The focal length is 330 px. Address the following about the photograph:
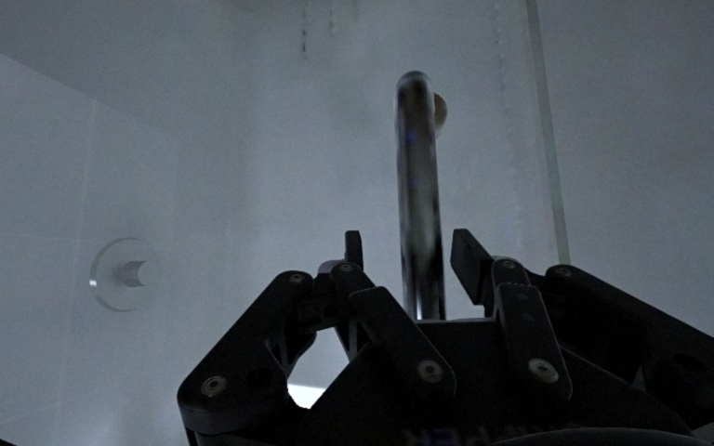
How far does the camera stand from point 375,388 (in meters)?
0.075

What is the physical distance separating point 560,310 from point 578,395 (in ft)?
0.172

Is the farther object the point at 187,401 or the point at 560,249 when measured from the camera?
the point at 560,249

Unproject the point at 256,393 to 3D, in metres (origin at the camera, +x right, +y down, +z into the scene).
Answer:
(-0.022, 0.037, 0.071)

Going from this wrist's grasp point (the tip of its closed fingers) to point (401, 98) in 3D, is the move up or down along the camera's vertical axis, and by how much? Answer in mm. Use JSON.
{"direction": "up", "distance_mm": 76}

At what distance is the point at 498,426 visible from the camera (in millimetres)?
66

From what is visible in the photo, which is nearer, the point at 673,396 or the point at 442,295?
the point at 673,396

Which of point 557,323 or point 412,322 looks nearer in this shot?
point 412,322

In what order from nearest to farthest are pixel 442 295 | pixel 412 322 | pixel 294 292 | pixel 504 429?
1. pixel 504 429
2. pixel 412 322
3. pixel 294 292
4. pixel 442 295

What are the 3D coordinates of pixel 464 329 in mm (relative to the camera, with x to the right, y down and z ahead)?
(31, 31, 94)

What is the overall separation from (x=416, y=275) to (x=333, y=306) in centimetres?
5.4

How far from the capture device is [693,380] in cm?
7.5

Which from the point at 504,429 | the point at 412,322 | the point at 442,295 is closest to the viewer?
the point at 504,429

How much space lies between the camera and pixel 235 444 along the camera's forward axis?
0.072 meters

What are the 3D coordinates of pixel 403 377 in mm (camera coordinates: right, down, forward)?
(10, 34, 71)

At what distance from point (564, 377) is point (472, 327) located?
0.027 metres

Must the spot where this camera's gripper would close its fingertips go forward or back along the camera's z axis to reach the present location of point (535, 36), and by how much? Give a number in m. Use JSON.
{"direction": "forward", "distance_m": 0.042}

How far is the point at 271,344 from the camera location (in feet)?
0.303

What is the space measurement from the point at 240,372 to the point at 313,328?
1.73 inches

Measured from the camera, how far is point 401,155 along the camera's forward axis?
0.546 ft

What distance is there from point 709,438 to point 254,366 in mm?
109

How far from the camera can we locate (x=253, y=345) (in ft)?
0.278

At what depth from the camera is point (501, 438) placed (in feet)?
0.211

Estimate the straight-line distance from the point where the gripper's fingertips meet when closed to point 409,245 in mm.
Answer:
12

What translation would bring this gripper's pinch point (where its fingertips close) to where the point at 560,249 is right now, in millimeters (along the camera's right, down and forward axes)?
(93, 4, 19)

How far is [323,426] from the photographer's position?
0.067 meters

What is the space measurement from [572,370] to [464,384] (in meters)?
0.028
